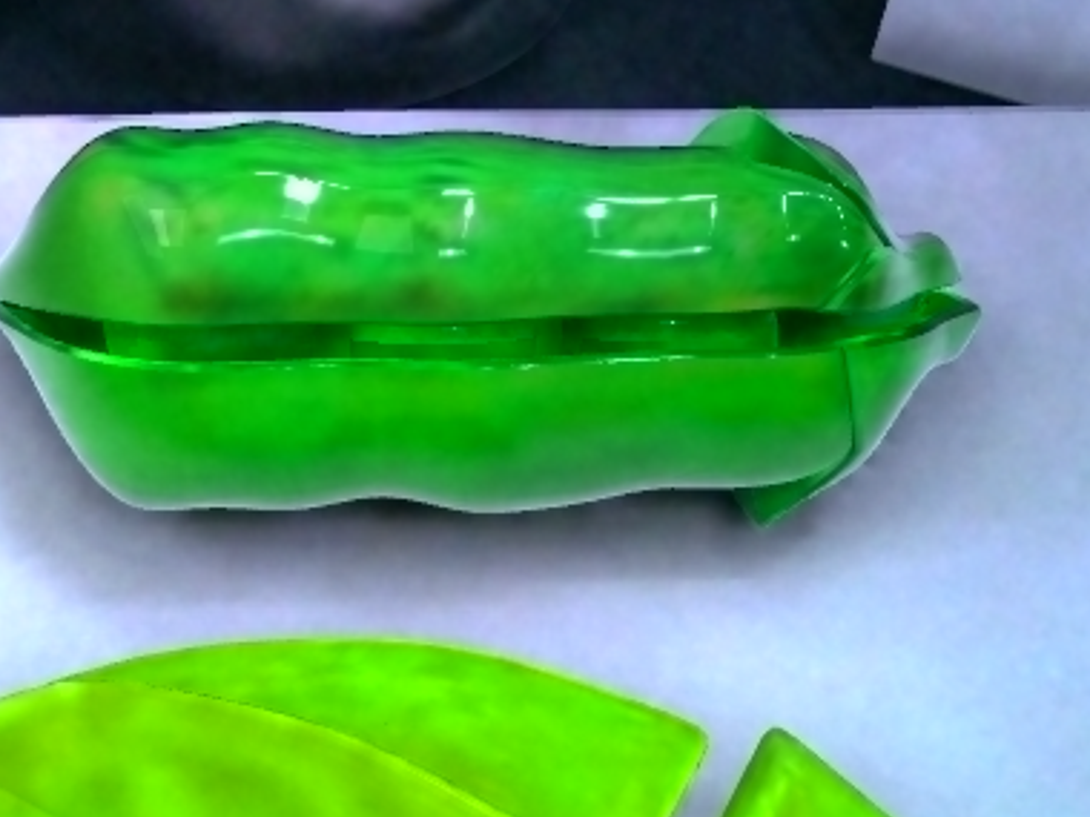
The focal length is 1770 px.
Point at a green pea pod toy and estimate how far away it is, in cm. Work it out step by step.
Location: (216, 431)
Edge pixels: (51, 415), (900, 408)
Apparent size = sqrt((900 - 51)**2 + (415 - 408)**2) = 849 px
Actual size ~ 7.1 cm
Distance = focal length * actual size / apparent size = 1770 * 7.1 / 849 = 14.8 cm
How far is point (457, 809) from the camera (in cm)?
9.3
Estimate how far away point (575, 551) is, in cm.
15.8
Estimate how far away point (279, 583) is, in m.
0.156
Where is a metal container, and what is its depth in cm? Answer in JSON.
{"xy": [193, 7], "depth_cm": 20.3}
